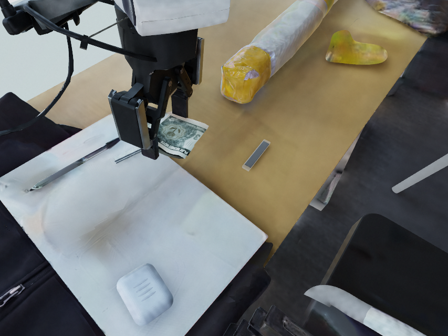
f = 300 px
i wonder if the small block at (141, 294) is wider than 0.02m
yes
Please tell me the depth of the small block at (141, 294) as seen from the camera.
0.292m
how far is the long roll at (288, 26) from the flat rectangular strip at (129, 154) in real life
0.404m
